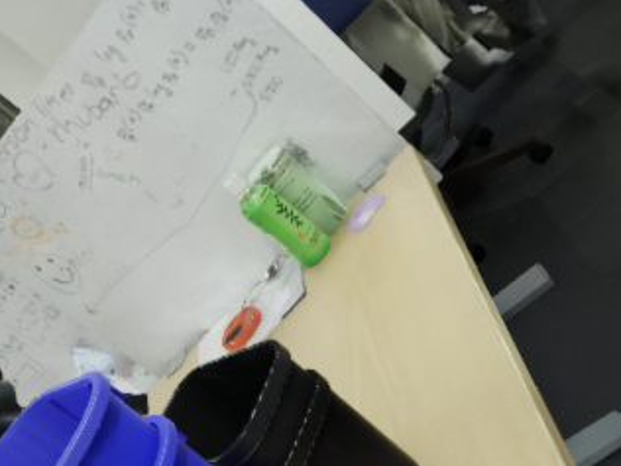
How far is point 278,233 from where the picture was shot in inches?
48.22

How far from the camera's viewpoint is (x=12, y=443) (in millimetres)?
544

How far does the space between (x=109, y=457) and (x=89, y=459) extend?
0.012 meters

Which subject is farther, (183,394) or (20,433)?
(183,394)

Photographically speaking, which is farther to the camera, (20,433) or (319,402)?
(319,402)

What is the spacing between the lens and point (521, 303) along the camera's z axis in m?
2.003

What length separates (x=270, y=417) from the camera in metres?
0.598

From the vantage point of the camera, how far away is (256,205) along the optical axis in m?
1.201

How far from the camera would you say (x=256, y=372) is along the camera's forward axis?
27.86 inches

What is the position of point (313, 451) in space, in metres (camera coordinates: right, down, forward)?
(0.002, 0.187, 0.618)

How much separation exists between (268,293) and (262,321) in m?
0.077

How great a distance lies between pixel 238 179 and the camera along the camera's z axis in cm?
120.4

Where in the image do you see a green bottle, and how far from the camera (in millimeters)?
[256,197], 1203 millimeters

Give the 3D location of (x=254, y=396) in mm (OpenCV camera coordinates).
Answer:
(-58, 169, 746)

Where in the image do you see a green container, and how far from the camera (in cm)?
(311, 193), 126.6 cm

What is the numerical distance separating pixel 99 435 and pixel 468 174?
218.0 cm

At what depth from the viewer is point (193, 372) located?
0.755m

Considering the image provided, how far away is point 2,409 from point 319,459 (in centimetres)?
28.9
